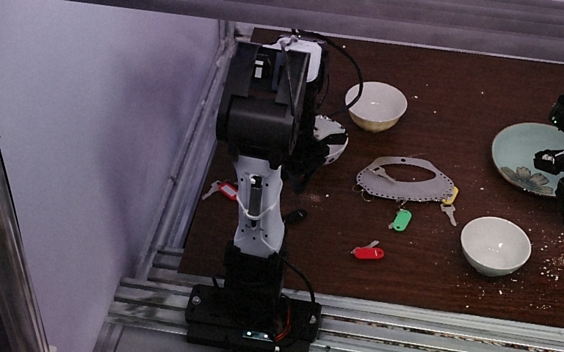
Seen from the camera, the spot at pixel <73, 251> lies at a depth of 1.11 meters.
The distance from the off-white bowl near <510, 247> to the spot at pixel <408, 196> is 0.20 meters.
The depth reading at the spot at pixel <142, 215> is 1.44 meters.
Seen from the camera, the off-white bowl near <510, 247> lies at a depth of 1.39 meters.
